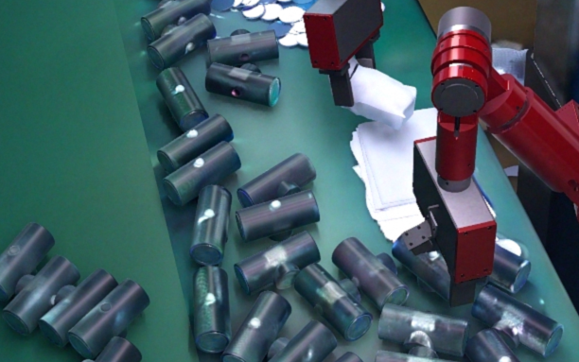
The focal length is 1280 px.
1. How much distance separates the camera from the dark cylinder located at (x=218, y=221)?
approximately 1.76 m
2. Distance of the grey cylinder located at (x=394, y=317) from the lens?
approximately 1.62 m
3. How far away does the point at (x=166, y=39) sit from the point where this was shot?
approximately 2.04 m
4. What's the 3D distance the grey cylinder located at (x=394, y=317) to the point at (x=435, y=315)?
approximately 0.05 m
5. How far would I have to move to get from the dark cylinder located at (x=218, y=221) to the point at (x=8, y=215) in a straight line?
approximately 0.33 m
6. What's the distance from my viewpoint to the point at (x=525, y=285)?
approximately 1.70 m
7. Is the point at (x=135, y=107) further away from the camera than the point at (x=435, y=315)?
yes
